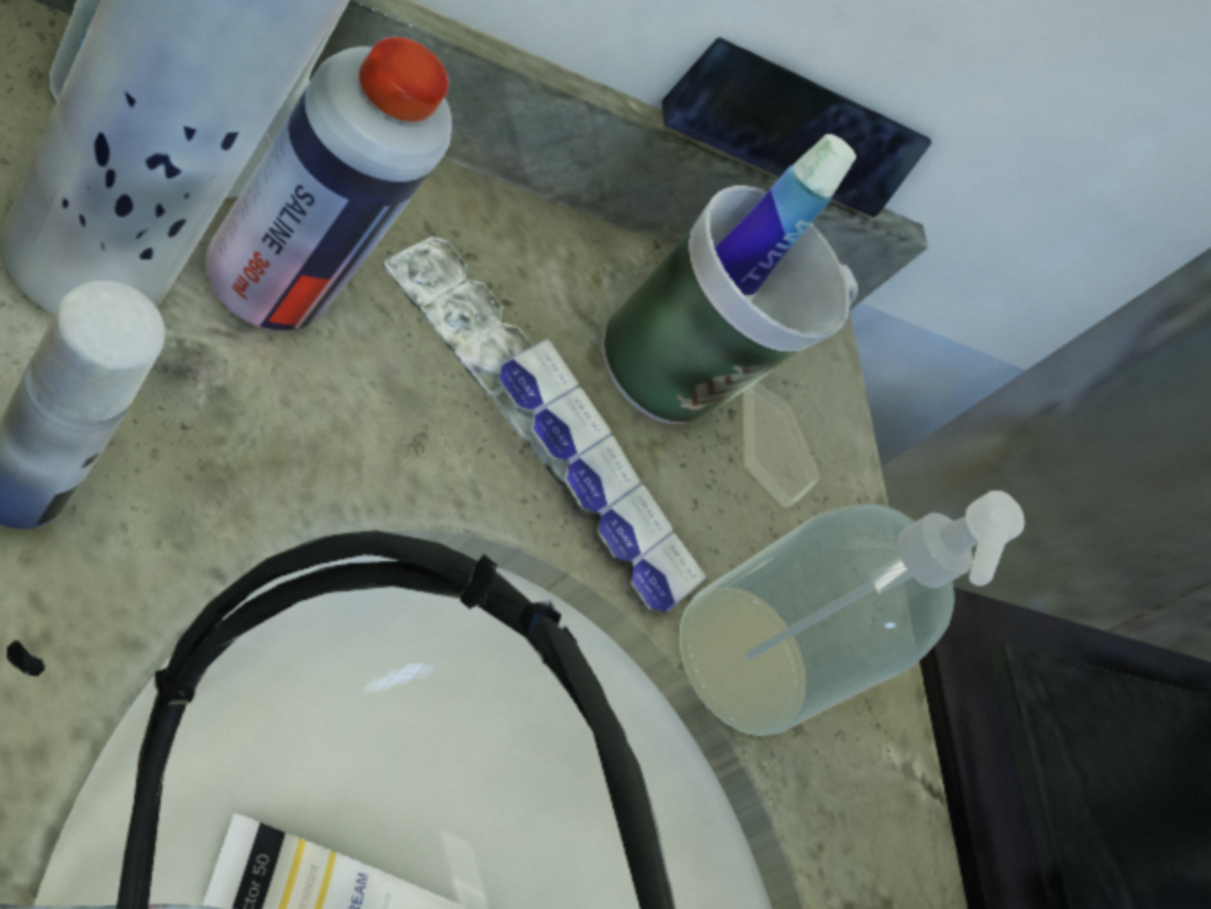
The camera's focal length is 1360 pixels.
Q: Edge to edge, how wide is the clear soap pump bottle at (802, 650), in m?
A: 0.076
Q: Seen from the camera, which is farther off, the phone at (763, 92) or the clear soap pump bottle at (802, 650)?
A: phone
